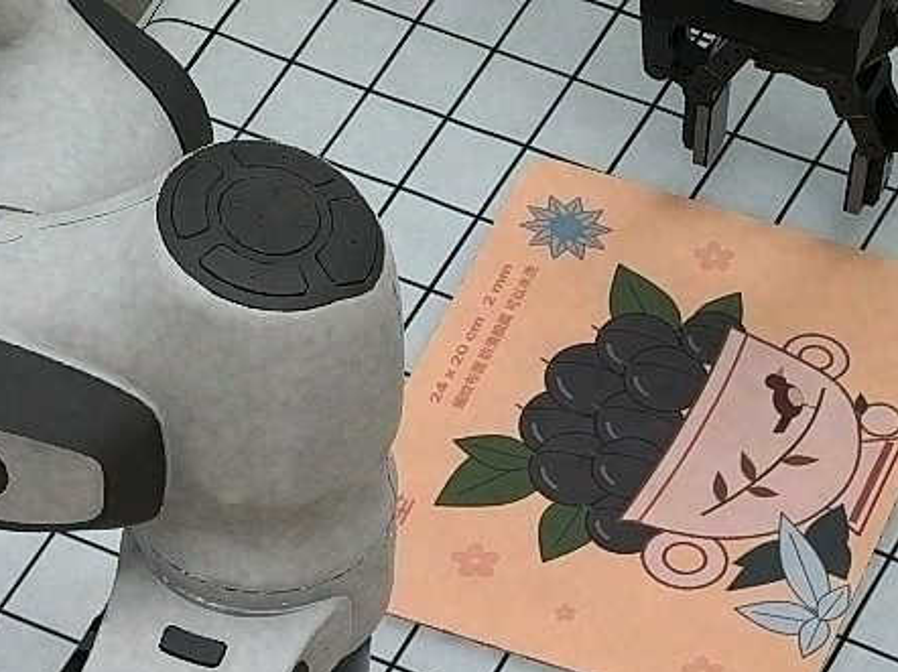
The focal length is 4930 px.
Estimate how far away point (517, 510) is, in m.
2.005
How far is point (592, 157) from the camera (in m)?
2.129
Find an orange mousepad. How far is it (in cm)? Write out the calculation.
Location: (683, 532)
Edges: (415, 365), (890, 515)
Apparent size = √((890 − 415)² + (515 − 365)²) = 498 px
True size ≈ 20.7 cm
Depth = focal length × true size / apparent size = 4930 × 20.7 / 498 = 204.9 cm
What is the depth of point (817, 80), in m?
2.032
